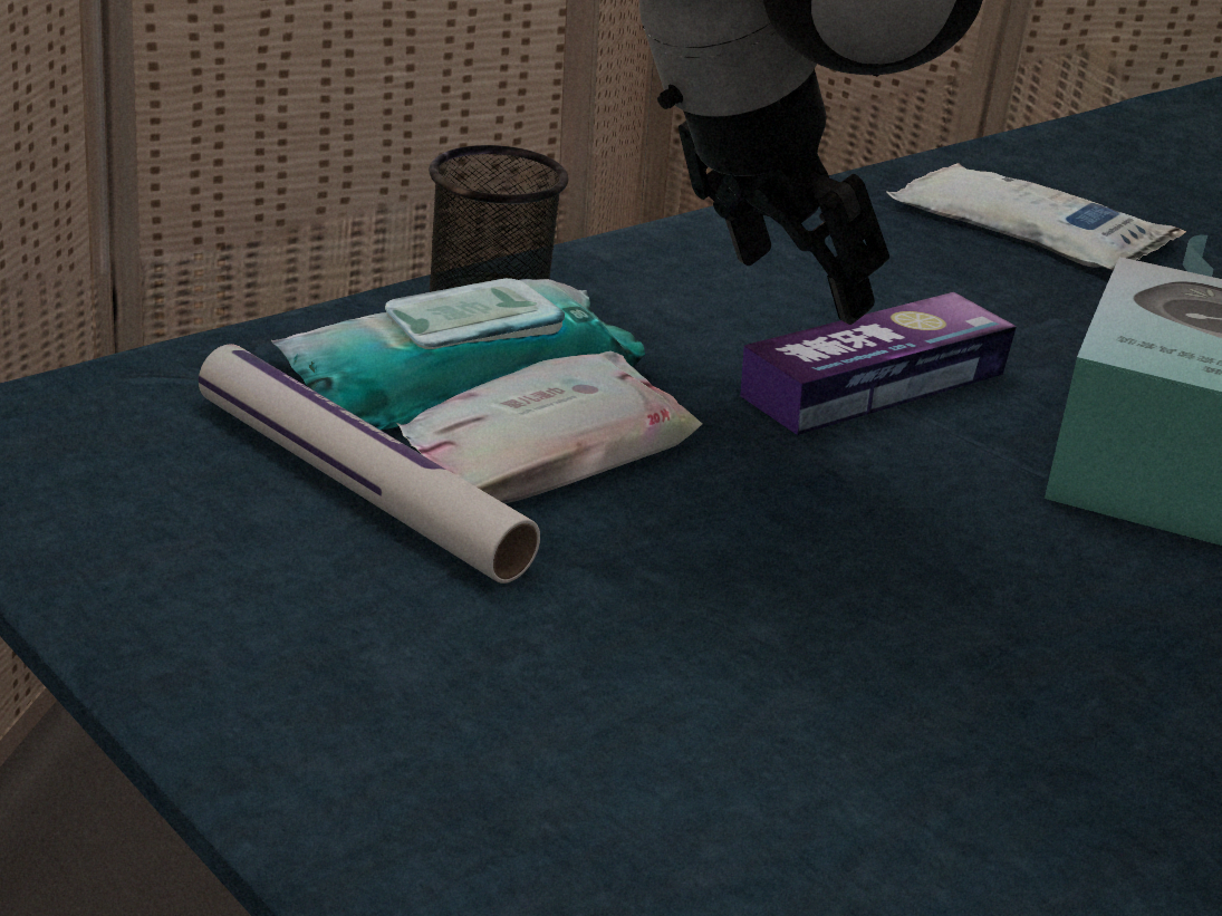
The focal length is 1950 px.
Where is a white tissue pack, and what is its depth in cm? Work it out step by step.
Pixel: (1018, 203)
Edge pixels: (916, 179), (1149, 252)
Size in the image = sqrt((1149 - 916)^2 + (252 - 179)^2) = 244 px
Physical size: about 19.0 cm
Depth = focal length * physical size / size in the image = 1950 * 19.0 / 244 = 151.8 cm
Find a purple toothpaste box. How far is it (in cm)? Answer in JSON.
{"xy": [891, 347], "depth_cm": 122.3}
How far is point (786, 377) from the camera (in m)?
1.18
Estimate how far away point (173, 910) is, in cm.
183.9
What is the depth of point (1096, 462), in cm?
112.2
